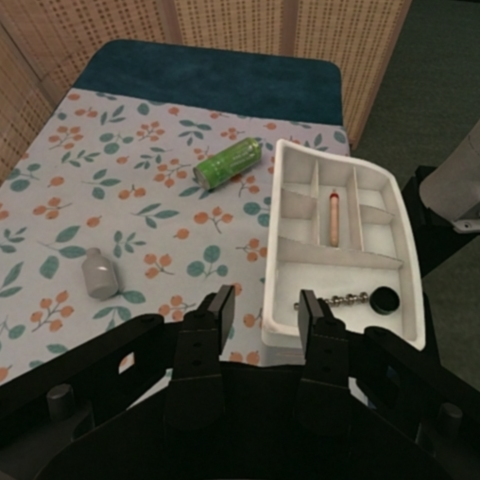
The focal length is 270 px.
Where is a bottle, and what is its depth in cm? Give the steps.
Location: (101, 266)
Endpoints: (92, 247), (104, 298)
Size in pixels = sqrt((104 - 92)^2 + (298 - 247)^2) = 52 px
Physical size: about 9.4 cm
Depth = focal length * physical size / size in pixels = 270 * 9.4 / 52 = 48.8 cm
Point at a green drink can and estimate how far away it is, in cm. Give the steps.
Location: (236, 162)
Endpoints: (197, 180), (259, 146)
Size in pixels = sqrt((259 - 197)^2 + (180 - 146)^2) = 71 px
Physical size: about 15.4 cm
Depth = focal length * physical size / size in pixels = 270 * 15.4 / 71 = 58.6 cm
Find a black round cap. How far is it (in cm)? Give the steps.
Location: (387, 300)
Endpoints: (374, 291), (394, 311)
Size in pixels = sqrt((394 - 374)^2 + (311 - 291)^2) = 28 px
Physical size: about 3.0 cm
Depth = focal length * physical size / size in pixels = 270 * 3.0 / 28 = 28.9 cm
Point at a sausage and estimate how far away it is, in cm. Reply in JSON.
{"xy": [334, 231], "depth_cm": 31.2}
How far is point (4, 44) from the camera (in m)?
0.755
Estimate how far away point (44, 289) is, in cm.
47.6
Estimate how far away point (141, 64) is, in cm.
78.7
